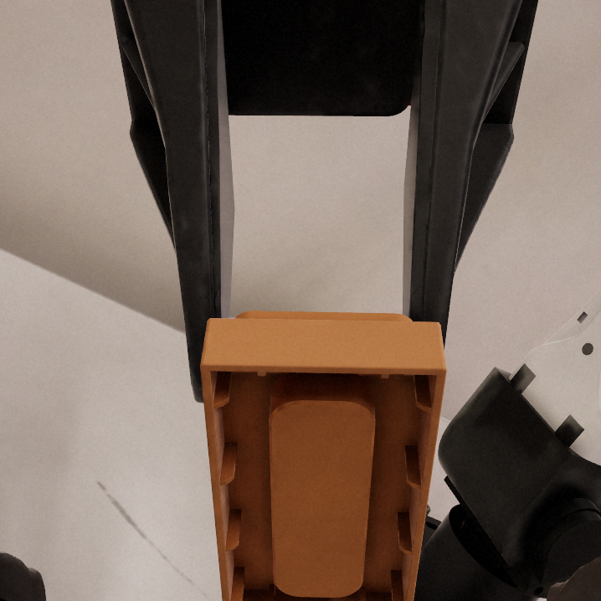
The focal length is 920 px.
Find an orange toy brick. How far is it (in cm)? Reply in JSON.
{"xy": [336, 555], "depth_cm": 14.6}
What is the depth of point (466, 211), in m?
0.181
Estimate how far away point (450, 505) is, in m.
0.674
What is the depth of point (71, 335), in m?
0.601
